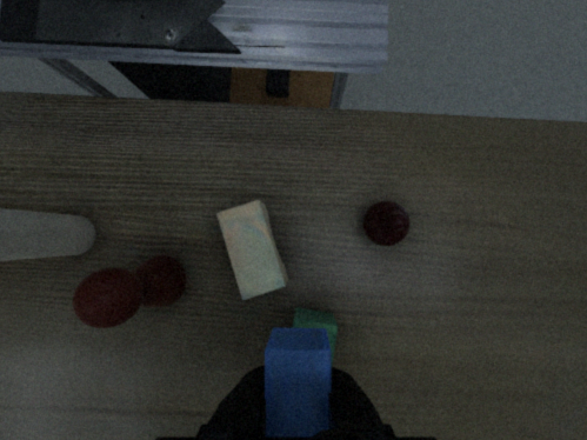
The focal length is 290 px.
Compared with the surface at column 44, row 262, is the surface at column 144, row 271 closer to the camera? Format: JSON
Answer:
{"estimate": true}
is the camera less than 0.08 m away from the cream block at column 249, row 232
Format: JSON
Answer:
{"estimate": false}
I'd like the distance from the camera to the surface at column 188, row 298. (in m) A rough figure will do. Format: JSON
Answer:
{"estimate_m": 0.22}
